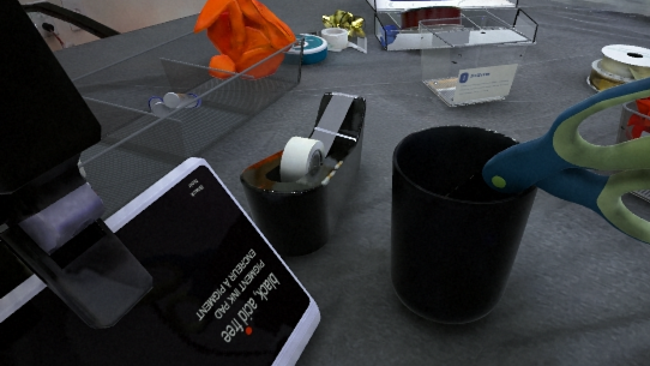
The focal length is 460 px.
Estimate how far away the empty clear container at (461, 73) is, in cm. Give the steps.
True span ~ 12.3 cm
Edges: (421, 64), (522, 57)
Span in pixels = sqrt((522 - 421)**2 + (64 - 57)**2) = 101 px
Distance from the camera = focal length * true span / span in pixels = 460 * 12.3 / 101 = 56.0 cm
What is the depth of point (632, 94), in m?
0.17
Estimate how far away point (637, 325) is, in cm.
30.0
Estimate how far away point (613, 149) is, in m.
0.20
